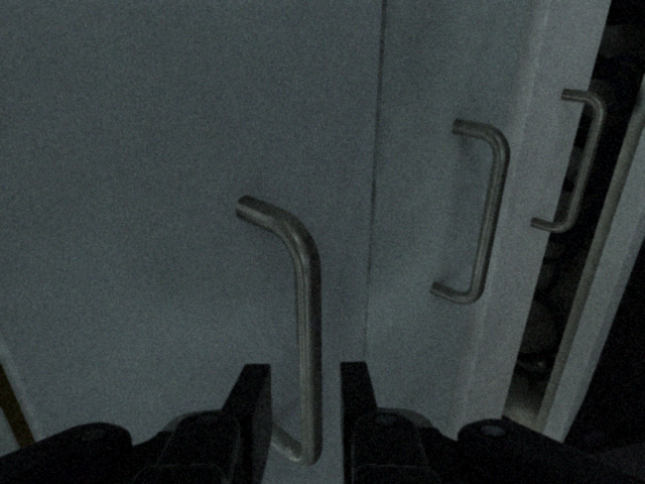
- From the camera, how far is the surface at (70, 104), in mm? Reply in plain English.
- The range from the camera to the surface at (70, 104) is 97 mm.
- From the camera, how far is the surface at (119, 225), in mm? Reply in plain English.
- The range from the camera to the surface at (119, 225) is 114 mm.
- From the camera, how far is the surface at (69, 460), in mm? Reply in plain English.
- The range from the camera to the surface at (69, 460) is 72 mm.
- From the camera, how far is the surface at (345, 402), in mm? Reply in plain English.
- The range from the camera to the surface at (345, 402) is 102 mm.
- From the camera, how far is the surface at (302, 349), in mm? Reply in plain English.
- The range from the camera to the surface at (302, 349) is 144 mm.
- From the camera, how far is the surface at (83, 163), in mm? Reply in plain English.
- The range from the camera to the surface at (83, 163) is 103 mm.
